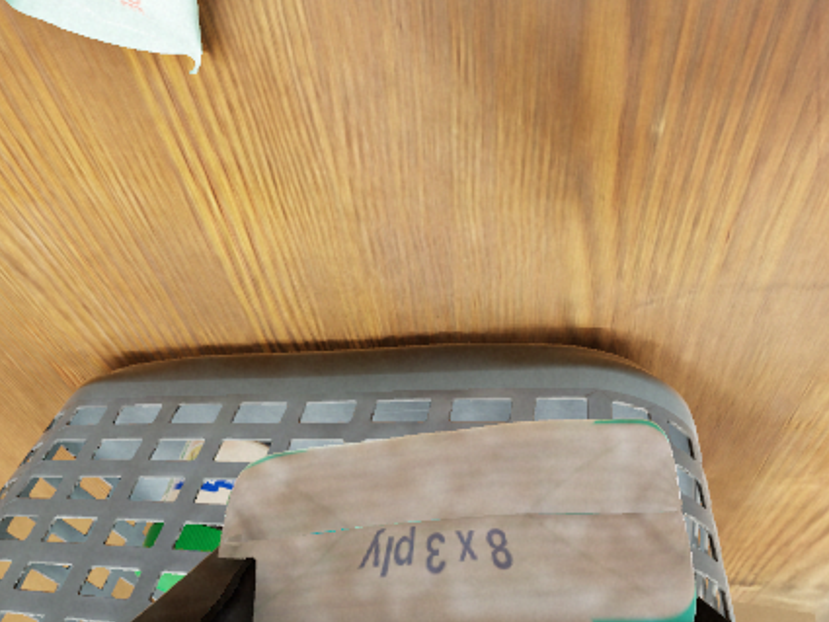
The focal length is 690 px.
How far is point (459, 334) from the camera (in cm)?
34.3
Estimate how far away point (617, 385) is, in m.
0.291
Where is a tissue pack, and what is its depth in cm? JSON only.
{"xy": [554, 521], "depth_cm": 7.0}
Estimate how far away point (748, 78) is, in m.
0.217
